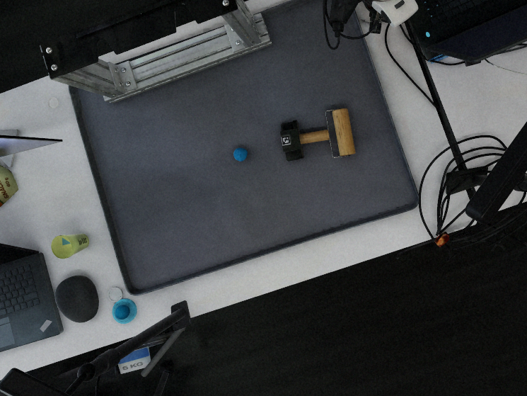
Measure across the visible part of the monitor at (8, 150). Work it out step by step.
Actual size ≈ 10.5 cm
Edges: (8, 129), (9, 167)
Apparent size = sqrt((9 - 8)^2 + (167 - 129)^2) = 38 px
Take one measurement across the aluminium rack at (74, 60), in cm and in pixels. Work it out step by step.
Actual size ≈ 44.4 cm
Edges: (54, 80), (248, 8)
Apparent size = sqrt((248 - 54)^2 + (80 - 8)^2) = 207 px
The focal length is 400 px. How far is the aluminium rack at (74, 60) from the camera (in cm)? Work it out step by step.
Distance from the camera = focal length * actual size / apparent size = 400 * 44.4 / 207 = 85.8 cm
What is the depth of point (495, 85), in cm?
103.1
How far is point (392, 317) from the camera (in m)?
1.72
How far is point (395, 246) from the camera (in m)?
1.05
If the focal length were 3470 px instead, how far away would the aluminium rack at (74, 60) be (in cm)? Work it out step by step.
Distance from the camera = focal length * actual size / apparent size = 3470 * 44.4 / 207 = 744.3 cm
